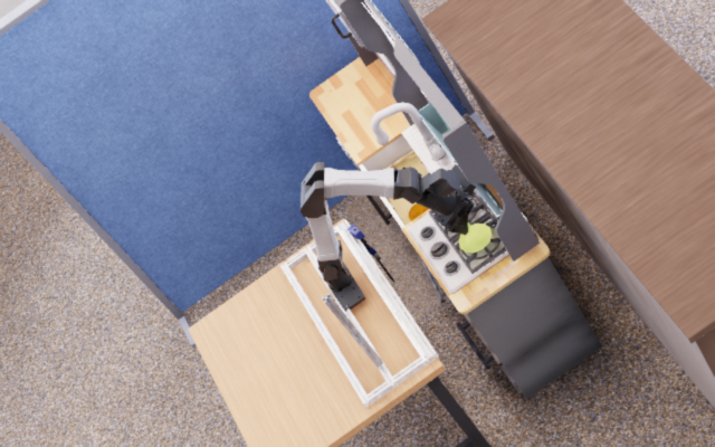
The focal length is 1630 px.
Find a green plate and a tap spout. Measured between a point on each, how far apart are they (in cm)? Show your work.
Green plate: pixel (475, 237), depth ≈ 439.2 cm
Tap spout: pixel (379, 132), depth ≈ 456.4 cm
Offset across the image ≈ 39.0 cm
Depth offset = 456.4 - 439.2 = 17.2 cm
Total distance = √(offset across the image² + depth offset²) = √(39.0² + 17.2²) = 42.6 cm
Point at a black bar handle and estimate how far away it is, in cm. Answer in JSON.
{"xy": [461, 327], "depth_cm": 478.5}
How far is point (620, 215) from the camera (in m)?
4.077
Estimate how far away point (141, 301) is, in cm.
564.4
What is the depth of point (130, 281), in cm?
572.8
